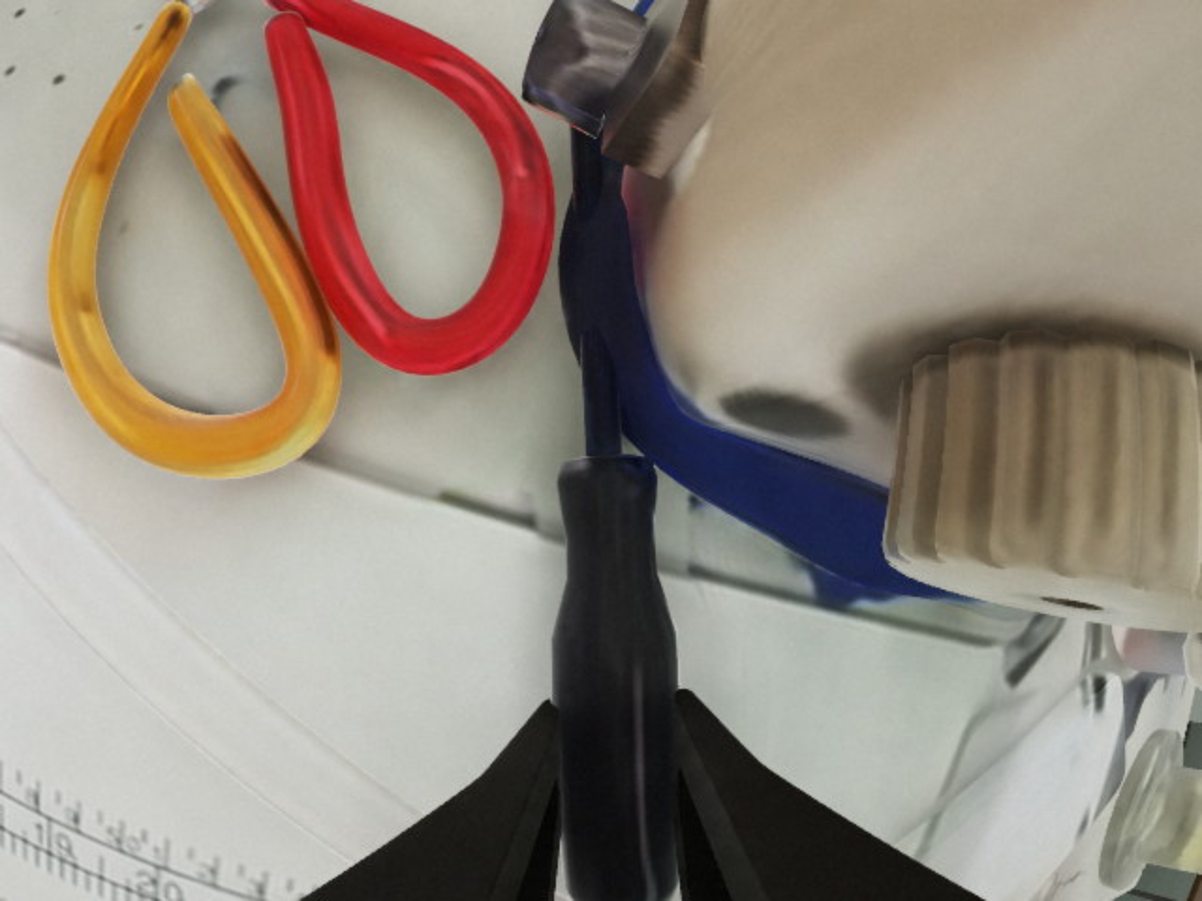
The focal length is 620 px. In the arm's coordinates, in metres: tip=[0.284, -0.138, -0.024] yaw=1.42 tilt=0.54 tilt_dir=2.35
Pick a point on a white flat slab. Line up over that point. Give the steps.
White flat slab: pixel (1050, 778)
Going straight down, the gripper lands at: (604, 710)
Offset right in the image: about 0.148 m
Offset up in the image: about -0.051 m
Image right, in the arm's axes = (cos(yaw), sin(yaw)) = (cos(1.42), sin(1.42)) = (0.150, 0.989)
Image up, in the arm's axes = (-sin(yaw), cos(yaw)) = (-0.989, 0.150)
Move = offset right * image right + offset up * image up = 0.148 * (0.150, 0.989) + (-0.051) * (-0.989, 0.150) = (0.073, 0.139) m
Target = tip + move = (0.284, -0.138) + (0.073, 0.139) = (0.357, 0.001) m
Distance to move = sqrt(0.073^2 + 0.139^2) = 0.157 m
Lined up already (within 0.02 m)? 0.157 >= 0.02, so no
